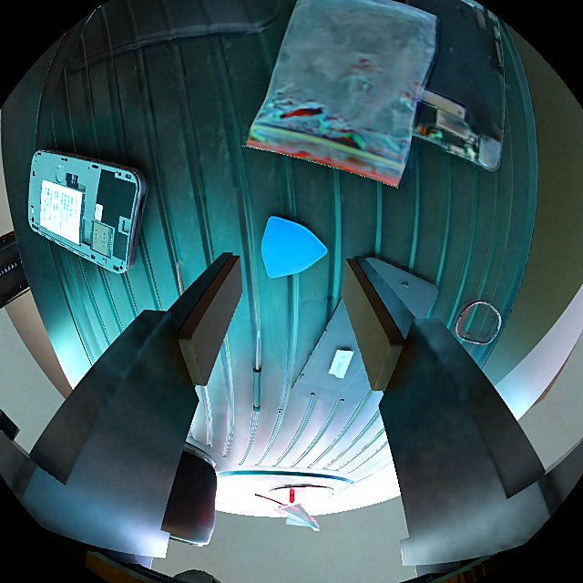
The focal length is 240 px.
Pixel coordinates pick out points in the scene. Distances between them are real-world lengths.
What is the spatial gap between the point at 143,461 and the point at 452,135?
154mm

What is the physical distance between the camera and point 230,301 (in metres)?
0.071

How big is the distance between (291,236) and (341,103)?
2.61 inches

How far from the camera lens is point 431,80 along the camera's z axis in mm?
67

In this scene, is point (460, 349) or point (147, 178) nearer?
point (460, 349)

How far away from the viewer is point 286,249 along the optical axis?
0.369 feet

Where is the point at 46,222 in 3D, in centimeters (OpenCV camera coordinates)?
(-16.5, -4.6, 9.2)

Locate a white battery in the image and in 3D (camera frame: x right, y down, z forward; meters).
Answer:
[66, 206], at (-0.135, -0.051, 0.089)

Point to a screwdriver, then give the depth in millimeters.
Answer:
(256, 392), 156 millimeters

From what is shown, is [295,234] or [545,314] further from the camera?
[545,314]

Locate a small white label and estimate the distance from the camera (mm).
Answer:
[339, 361], 143 mm

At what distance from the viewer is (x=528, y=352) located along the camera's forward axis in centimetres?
15.4

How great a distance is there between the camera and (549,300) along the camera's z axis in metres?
0.125

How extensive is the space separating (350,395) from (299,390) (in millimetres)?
39

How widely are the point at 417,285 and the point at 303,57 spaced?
12.9 centimetres

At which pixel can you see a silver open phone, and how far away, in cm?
[110, 207], 9.2 cm

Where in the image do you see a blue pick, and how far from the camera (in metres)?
(282,250), 0.113 metres

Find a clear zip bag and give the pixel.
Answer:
[352,117]

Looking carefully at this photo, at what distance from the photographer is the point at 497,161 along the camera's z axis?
0.079m

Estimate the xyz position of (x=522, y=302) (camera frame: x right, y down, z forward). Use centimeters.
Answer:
(18.7, 0.9, 12.7)

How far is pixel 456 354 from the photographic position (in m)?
0.029

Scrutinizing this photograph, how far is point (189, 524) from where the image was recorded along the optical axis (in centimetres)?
14.5
